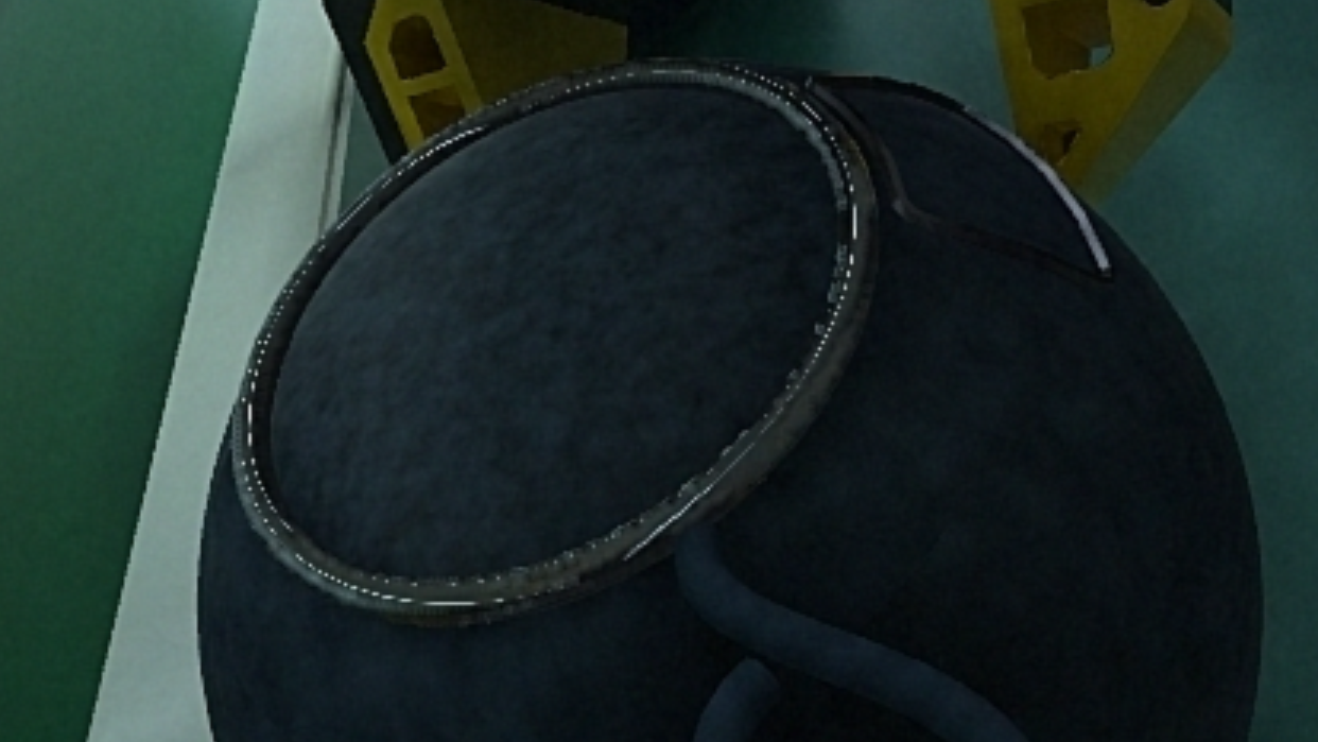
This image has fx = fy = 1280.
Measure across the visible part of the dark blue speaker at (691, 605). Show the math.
Real size ≈ 10.7 cm
Opposite edges: (198, 605), (1263, 605)
Size in pixels = 1263 - 198 = 1065 px
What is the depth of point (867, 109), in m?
0.139
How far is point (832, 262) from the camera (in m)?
0.120
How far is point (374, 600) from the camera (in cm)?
11.2
